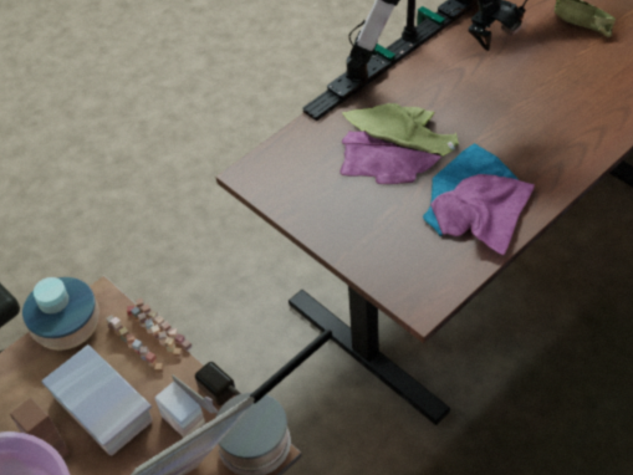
How much depth separates the pale blue box at [95, 392] from the green cloth at [590, 20]?
79 cm.
Quick one: depth of the purple cloth at [506, 198]?
274 cm.
Camera-wise, the spot at [217, 69] or the round container lid at [81, 307], which is closer?
The round container lid at [81, 307].
Guess how far the blue cloth at [474, 163] is from the lens.
285 cm.
i need the depth for the spot at [340, 47]
432 cm.
For my depth test, please say which of the spot at [408, 335] and the spot at [422, 223] is the farther object.
The spot at [408, 335].
Give me the range from the camera to the spot at [510, 238].
265 cm.
